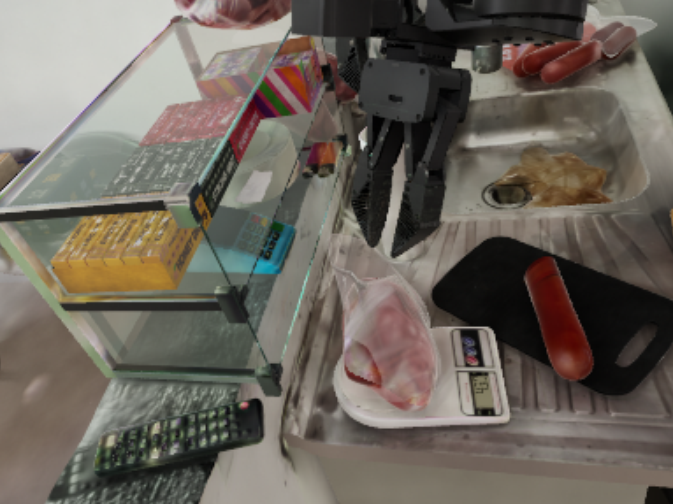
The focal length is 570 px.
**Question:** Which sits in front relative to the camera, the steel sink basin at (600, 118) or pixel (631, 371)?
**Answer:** In this photo, of the steel sink basin at (600, 118) and pixel (631, 371), the one closer to the camera is pixel (631, 371).

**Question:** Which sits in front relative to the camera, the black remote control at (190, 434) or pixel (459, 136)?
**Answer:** In this photo, of the black remote control at (190, 434) and pixel (459, 136), the one closer to the camera is the black remote control at (190, 434).

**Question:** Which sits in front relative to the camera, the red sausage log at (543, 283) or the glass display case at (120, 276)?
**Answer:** In this photo, of the red sausage log at (543, 283) and the glass display case at (120, 276), the one closer to the camera is the glass display case.

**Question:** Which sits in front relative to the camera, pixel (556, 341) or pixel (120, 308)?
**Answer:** In this photo, of pixel (556, 341) and pixel (120, 308), the one closer to the camera is pixel (120, 308).

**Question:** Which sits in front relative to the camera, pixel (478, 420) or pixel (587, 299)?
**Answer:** In this photo, of pixel (478, 420) and pixel (587, 299), the one closer to the camera is pixel (478, 420).

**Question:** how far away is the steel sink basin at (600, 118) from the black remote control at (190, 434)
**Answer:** The estimated distance from the steel sink basin at (600, 118) to the black remote control at (190, 434) is 103.9 centimetres.

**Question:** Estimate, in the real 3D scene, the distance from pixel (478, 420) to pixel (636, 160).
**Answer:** The Euclidean distance from pixel (478, 420) to pixel (636, 160) measures 58.7 centimetres.

